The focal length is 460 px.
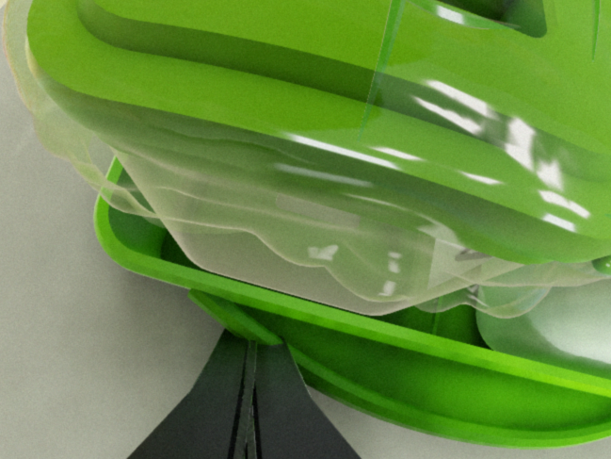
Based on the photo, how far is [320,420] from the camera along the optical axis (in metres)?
0.057

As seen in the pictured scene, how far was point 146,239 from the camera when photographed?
0.103 meters

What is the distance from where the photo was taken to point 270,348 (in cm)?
7.7

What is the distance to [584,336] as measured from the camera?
0.244 ft

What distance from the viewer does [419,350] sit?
0.080m

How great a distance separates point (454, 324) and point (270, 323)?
0.191 ft

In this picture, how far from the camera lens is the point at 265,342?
7.8 centimetres

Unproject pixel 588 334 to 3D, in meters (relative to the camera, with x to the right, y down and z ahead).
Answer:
(0.052, 0.018, 0.073)

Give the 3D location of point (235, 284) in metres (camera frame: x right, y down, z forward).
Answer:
(-0.012, 0.009, 0.079)

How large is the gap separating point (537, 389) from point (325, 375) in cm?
4.6

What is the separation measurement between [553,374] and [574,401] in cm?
1.2

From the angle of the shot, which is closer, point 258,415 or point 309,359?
point 258,415

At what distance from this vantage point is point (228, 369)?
6.8 centimetres

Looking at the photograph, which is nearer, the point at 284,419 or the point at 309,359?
the point at 284,419

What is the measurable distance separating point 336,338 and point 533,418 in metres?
0.045

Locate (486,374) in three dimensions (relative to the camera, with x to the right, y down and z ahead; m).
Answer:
(0.036, 0.028, 0.084)

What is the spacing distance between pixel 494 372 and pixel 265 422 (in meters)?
0.051

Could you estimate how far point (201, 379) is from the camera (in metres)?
0.064

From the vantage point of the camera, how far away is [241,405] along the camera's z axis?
6.0 cm

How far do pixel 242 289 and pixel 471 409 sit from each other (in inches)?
1.95

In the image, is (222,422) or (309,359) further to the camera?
(309,359)
